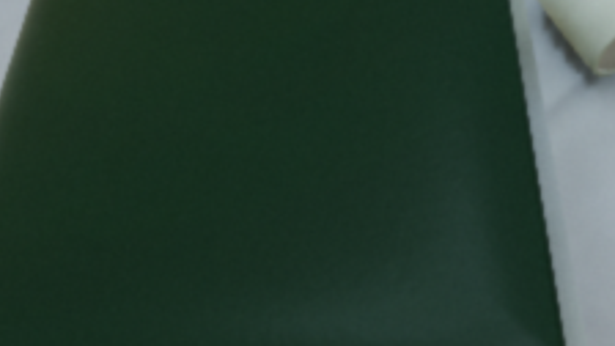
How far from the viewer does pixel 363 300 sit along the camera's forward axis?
0.073 metres

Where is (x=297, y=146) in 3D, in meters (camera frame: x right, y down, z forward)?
(-0.001, -0.004, 0.087)

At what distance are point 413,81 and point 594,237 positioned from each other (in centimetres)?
18.2

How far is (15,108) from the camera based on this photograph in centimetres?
12.2

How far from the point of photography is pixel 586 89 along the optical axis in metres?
0.263

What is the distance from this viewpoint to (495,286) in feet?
0.223

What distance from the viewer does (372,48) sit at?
0.295 ft

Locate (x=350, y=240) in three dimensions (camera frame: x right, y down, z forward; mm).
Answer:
(5, 8, 77)

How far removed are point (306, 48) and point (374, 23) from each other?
0.035 feet

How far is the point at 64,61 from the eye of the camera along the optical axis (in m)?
0.121

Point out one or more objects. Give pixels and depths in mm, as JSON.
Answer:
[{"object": "green watch box", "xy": [240, 221], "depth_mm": 85}]

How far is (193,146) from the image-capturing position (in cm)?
9.6

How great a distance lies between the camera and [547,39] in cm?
27.5

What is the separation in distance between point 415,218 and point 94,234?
49 mm

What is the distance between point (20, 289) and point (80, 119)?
0.031 m
